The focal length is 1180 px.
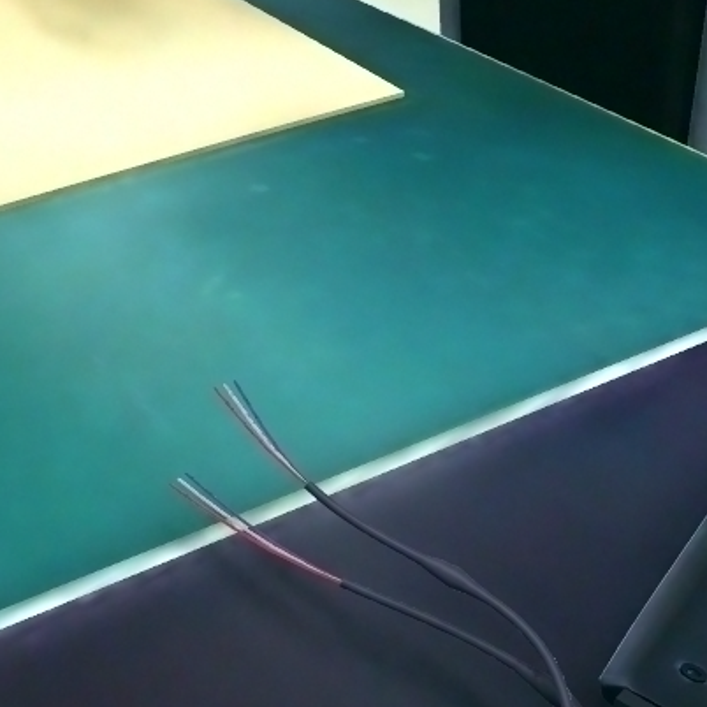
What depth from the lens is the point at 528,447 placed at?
0.940ft

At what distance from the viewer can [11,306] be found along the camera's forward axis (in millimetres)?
330

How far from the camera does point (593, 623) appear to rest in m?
0.242

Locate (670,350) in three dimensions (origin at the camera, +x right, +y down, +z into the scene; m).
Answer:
(0.087, -0.001, 0.323)

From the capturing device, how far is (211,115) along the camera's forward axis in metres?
0.426

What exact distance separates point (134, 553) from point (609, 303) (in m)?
0.164

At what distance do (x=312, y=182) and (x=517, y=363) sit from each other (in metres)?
0.111

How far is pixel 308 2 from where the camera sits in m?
0.522

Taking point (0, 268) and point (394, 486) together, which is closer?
point (394, 486)

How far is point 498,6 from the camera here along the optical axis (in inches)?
26.52

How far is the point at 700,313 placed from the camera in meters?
0.347

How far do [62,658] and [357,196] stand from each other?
0.205 meters

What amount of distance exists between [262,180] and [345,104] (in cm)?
6.2

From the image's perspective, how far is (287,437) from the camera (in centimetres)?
29.2

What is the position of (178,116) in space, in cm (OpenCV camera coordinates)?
(-6.1, -8.2, 42.3)

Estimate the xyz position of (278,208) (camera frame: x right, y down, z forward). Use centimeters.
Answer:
(-2.3, -4.6, 38.1)

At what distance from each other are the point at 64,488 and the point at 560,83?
0.472 metres

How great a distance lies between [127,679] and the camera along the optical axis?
22.5 cm

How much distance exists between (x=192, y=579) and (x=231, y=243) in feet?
0.464
